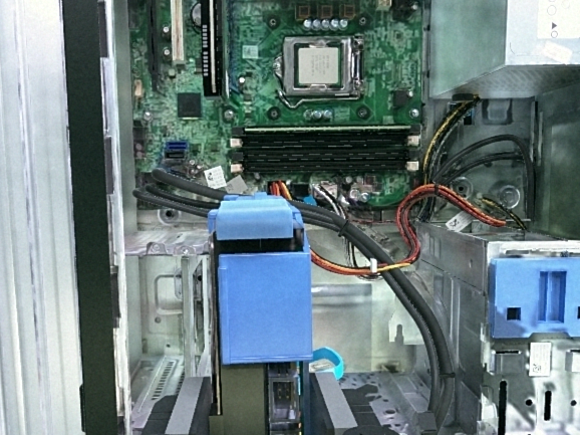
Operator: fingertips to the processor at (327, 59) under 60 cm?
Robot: yes
